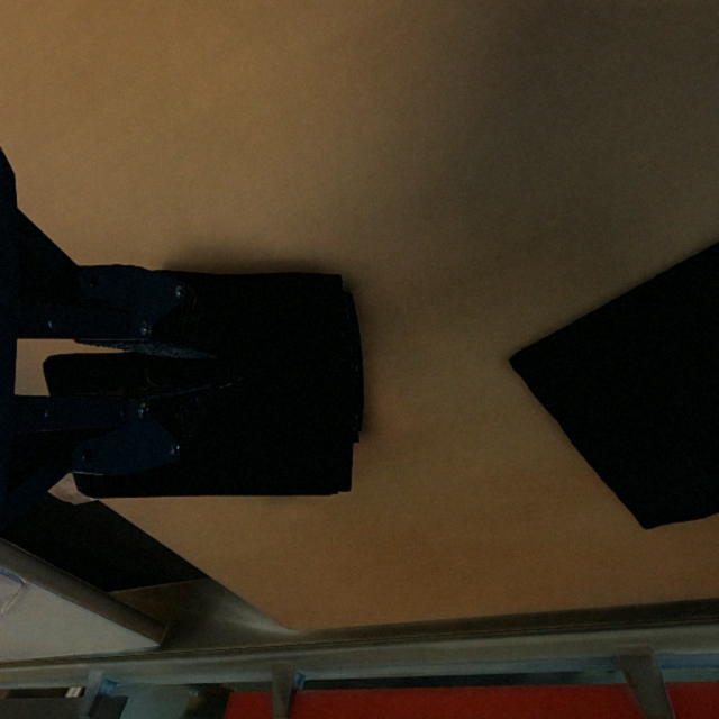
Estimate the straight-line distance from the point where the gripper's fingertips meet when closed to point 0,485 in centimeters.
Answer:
13.2

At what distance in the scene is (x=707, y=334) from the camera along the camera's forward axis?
0.271 metres

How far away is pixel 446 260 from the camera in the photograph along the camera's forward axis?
0.254 metres

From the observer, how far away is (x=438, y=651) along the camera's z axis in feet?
2.096

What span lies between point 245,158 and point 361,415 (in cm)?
22.2

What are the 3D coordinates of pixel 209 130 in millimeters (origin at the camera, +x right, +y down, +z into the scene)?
(-86, -132, 216)

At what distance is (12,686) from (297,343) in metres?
1.485

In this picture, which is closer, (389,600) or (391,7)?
(391,7)

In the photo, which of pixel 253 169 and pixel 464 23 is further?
pixel 253 169

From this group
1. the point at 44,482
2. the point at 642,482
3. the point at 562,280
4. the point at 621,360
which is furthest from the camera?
the point at 642,482

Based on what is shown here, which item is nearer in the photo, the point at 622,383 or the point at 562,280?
the point at 562,280

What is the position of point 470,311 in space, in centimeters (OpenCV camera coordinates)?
(8.2, -3.5, 27.7)

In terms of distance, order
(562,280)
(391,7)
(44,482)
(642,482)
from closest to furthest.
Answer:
(44,482) → (391,7) → (562,280) → (642,482)

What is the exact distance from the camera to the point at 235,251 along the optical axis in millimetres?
260

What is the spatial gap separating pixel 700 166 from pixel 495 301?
5.09 inches

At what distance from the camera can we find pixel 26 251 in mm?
87

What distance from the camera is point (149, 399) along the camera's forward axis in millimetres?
126

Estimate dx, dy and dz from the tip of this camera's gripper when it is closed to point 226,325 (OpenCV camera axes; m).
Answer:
(-0.016, -0.030, 0.071)

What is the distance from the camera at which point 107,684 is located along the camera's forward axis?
2.886 feet

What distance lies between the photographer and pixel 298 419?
200 mm

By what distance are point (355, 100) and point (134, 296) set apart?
0.533 feet

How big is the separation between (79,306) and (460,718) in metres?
0.791

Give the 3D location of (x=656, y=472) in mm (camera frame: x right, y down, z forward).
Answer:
(292, 111, 368)

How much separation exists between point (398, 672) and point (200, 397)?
77.0cm

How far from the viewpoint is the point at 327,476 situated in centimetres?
21.3

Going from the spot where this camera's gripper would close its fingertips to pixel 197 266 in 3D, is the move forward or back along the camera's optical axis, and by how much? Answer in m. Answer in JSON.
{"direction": "forward", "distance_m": 0.075}

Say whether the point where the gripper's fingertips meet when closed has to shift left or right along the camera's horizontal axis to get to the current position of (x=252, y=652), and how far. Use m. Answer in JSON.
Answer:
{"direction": "left", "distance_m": 0.140}
